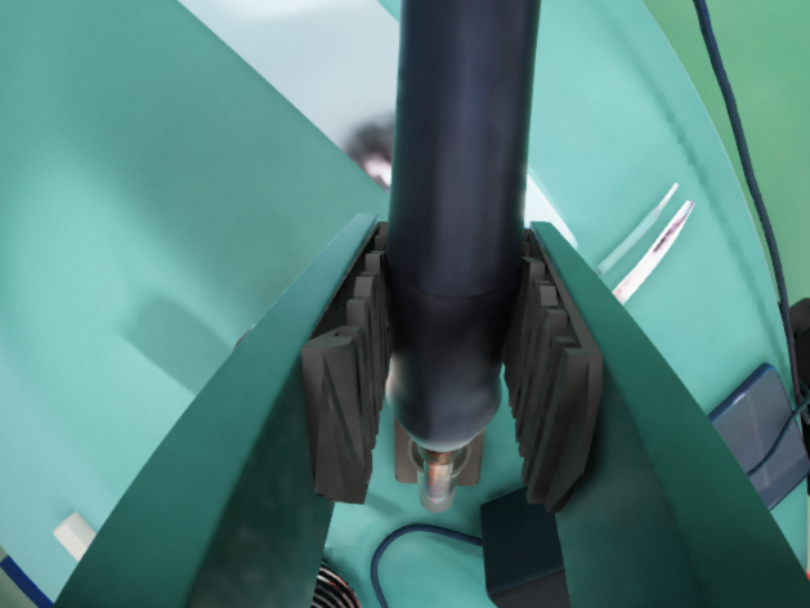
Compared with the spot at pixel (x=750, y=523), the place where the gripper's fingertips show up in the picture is higher.
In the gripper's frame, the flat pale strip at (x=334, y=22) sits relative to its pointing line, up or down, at 8cm up.
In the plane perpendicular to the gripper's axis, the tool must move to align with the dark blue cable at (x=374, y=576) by 6cm left and 33cm down.
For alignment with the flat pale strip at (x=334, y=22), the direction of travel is left.
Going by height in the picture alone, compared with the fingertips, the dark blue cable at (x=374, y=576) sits lower.
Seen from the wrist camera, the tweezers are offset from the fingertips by 12cm right.
